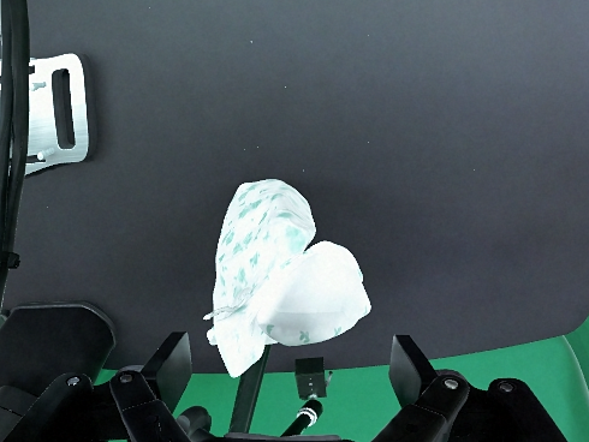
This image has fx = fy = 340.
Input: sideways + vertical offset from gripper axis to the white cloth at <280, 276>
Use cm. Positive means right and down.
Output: [-0.7, -1.3]
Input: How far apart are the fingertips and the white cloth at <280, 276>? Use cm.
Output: 6.4
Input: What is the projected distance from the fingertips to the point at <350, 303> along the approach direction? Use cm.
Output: 5.5
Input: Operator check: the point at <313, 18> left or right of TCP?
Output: right
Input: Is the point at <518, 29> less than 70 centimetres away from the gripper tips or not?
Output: yes
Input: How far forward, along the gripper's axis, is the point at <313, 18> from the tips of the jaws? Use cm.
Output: 17.8
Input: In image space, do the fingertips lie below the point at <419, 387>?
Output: no
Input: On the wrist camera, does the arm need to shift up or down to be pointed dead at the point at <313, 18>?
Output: up
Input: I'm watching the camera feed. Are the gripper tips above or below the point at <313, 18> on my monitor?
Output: below
